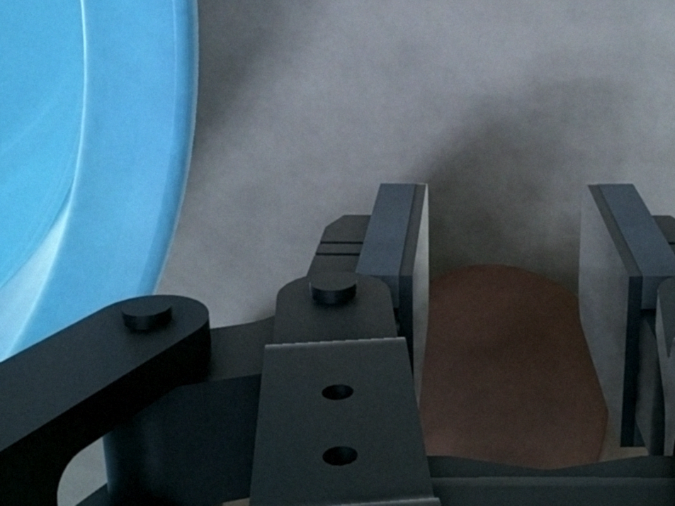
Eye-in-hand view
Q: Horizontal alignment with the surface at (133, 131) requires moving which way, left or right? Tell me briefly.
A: Left for the surface at (133, 131).
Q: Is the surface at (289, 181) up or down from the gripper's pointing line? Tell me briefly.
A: Move down.
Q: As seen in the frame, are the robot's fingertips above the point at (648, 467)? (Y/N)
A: Y.
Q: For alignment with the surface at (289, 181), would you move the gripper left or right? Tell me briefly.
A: It's left for the surface at (289, 181).
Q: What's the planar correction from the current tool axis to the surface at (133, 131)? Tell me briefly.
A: Shift 2.1 in left and 0.7 in up.
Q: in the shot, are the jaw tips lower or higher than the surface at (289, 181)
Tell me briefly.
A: In the shot, the jaw tips appear lower than the surface at (289, 181).
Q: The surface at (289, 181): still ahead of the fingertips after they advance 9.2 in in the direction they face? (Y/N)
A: N
